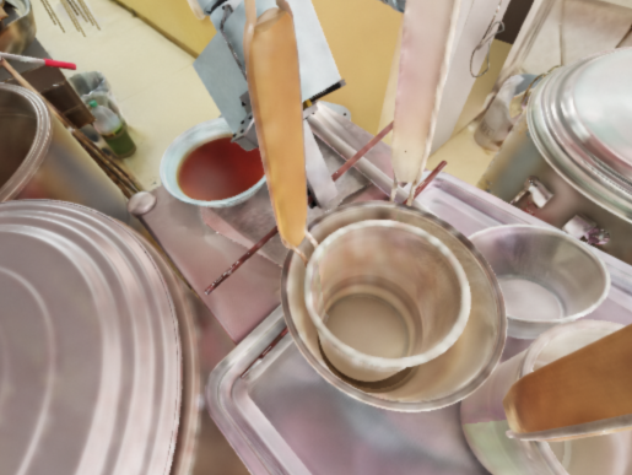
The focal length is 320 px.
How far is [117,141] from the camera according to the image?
1561mm

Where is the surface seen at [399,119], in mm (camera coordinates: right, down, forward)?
(60, -86, 242)

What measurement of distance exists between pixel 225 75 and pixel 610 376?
33.2 cm

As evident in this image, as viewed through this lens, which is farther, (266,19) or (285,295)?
(285,295)

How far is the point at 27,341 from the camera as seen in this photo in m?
0.29

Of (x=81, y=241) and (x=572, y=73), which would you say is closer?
(x=81, y=241)

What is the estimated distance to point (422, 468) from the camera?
31.3cm

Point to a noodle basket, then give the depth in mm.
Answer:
(416,295), 334 mm

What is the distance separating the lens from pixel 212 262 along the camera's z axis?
435 millimetres

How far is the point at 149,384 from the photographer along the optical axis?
0.28m

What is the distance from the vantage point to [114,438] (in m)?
0.26

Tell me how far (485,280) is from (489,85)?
198.1 centimetres

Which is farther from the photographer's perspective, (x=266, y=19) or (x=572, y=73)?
(x=572, y=73)

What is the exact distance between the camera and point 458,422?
0.33 meters

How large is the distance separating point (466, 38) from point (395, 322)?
1084mm

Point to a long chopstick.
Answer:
(242, 262)

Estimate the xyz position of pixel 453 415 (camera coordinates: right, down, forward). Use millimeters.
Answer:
(136, 179, 336)

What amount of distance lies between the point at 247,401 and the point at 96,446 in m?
0.14

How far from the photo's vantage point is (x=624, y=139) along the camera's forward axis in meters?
0.43
